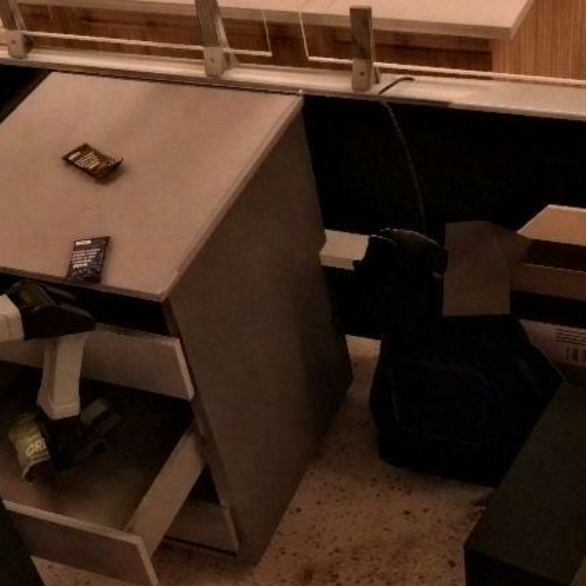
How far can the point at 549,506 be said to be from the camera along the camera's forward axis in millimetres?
2056

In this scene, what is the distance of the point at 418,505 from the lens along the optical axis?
262.9cm

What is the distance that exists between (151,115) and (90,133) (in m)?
0.130

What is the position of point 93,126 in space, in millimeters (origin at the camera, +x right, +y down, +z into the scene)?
(-411, -341, 2413)

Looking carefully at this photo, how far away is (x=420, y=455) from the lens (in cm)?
265.2

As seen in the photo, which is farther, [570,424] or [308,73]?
[308,73]

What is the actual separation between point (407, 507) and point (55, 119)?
3.798 ft

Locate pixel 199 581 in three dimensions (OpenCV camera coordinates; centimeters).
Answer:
(-21.0, 64.7, 255.3)

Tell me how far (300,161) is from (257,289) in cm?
30.2

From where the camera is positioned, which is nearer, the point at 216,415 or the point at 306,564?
the point at 216,415

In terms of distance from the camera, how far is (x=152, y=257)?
2049mm

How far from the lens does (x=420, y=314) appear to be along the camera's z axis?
2341 millimetres

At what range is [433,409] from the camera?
2465mm

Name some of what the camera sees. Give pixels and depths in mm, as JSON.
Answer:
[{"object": "dark brown snack bar", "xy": [90, 156], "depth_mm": 2300}, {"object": "navy blue snack bar", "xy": [78, 271], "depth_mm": 2021}, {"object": "black backpack", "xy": [531, 409], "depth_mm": 2419}, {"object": "black computer case", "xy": [574, 465], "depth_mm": 2121}]

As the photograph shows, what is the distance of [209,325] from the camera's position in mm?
2147

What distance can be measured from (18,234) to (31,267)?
112 mm

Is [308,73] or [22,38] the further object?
[22,38]

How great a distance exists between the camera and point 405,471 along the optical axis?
2.710m
